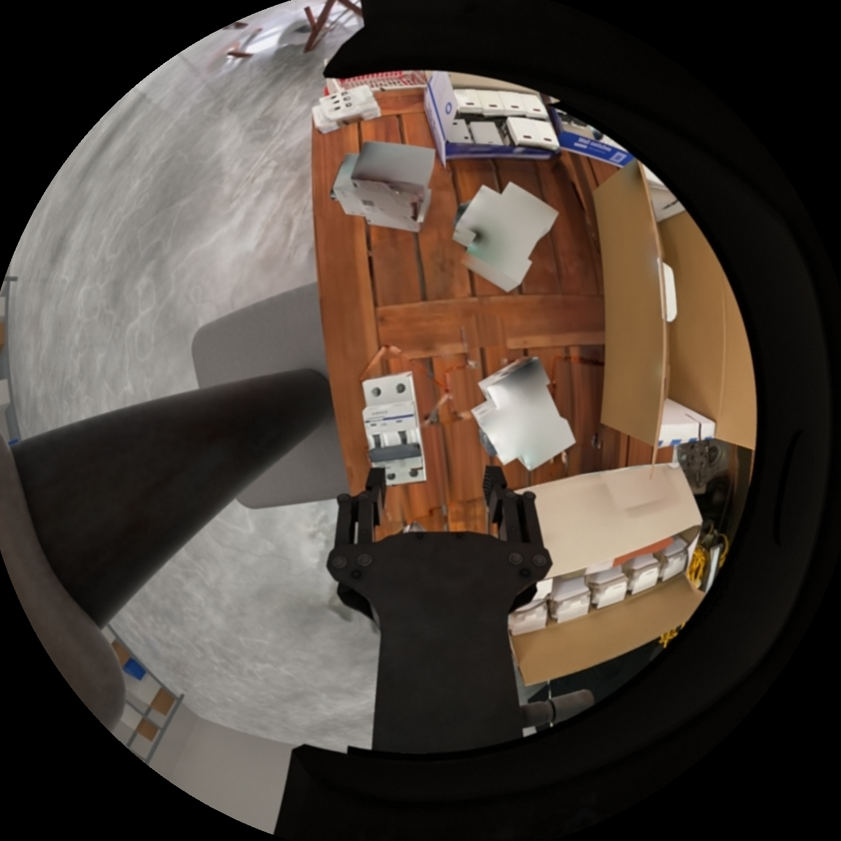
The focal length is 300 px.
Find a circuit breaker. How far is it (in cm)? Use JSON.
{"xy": [400, 412], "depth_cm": 22.3}
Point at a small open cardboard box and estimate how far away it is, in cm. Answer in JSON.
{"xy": [439, 110], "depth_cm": 17.9}
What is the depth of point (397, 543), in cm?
11.6
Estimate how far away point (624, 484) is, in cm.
27.3
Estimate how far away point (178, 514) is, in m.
0.16
